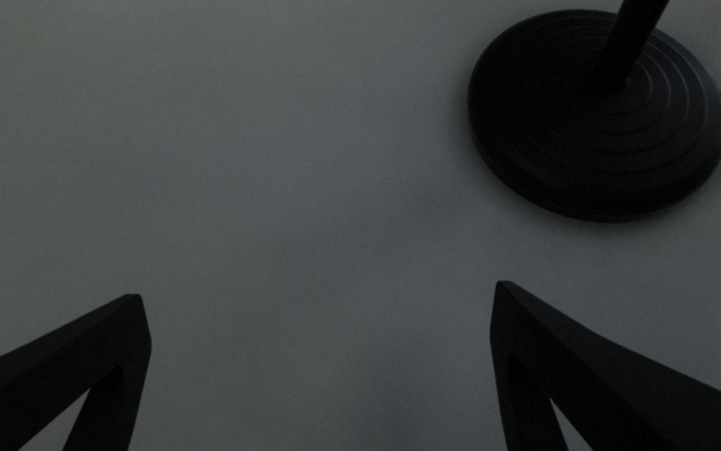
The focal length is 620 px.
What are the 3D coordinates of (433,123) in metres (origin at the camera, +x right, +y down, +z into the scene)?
(0.034, -0.047, 0.287)

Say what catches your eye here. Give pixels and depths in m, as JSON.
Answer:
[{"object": "black desk stand", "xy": [628, 120], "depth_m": 0.256}]

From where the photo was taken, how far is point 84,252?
10.10 inches

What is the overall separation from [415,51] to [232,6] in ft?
0.33

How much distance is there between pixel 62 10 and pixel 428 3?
0.629 ft

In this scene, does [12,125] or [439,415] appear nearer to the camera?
[439,415]

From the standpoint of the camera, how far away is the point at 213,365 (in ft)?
0.77

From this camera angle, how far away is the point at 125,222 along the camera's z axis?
263 mm

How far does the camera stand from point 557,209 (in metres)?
0.26

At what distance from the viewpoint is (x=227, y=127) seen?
0.29 m

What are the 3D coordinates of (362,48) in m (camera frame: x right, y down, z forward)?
(0.001, -0.088, 0.310)

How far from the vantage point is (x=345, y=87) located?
0.30m

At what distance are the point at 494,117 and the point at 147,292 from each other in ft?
0.53

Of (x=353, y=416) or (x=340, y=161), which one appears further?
(x=340, y=161)

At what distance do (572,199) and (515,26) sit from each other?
0.09 m

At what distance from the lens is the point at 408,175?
0.27 m

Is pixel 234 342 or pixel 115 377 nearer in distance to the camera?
pixel 115 377

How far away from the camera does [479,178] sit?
273 mm
